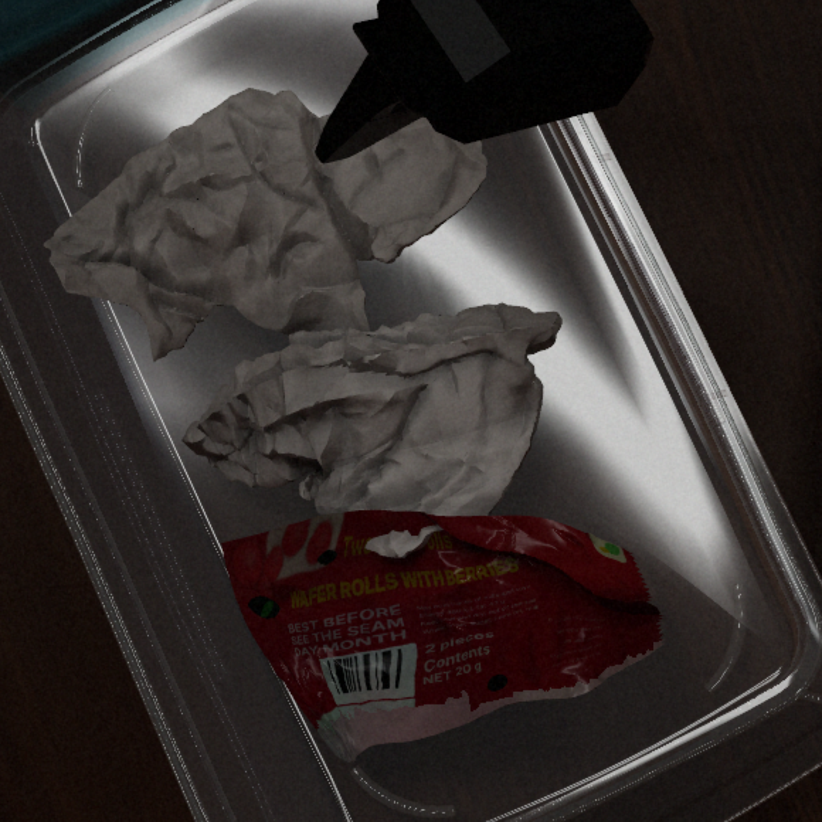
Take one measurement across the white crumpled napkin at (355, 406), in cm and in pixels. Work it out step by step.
Actual span ≈ 10.4 cm
Edges: (209, 405), (541, 409)
Span in pixels = √((541 − 209)² + (409 − 405)²) = 332 px
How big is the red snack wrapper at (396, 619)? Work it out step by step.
Actual span ≈ 12.2 cm
Edges: (266, 658), (629, 552)
Span in pixels = √((629 − 266)² + (658 − 552)²) = 378 px
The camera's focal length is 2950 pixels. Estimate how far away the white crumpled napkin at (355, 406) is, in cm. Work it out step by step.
Depth = focal length × actual span / span in pixels = 2950 × 10.4 / 332 = 92.4 cm
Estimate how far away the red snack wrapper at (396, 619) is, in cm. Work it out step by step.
Depth = focal length × actual span / span in pixels = 2950 × 12.2 / 378 = 95.2 cm
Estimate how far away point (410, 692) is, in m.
0.910
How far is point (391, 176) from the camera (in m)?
0.948
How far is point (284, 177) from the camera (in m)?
0.933
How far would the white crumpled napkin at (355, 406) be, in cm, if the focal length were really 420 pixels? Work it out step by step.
Depth = focal length × actual span / span in pixels = 420 × 10.4 / 332 = 13.2 cm
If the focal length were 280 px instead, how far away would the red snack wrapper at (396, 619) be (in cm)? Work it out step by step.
Depth = focal length × actual span / span in pixels = 280 × 12.2 / 378 = 9.0 cm
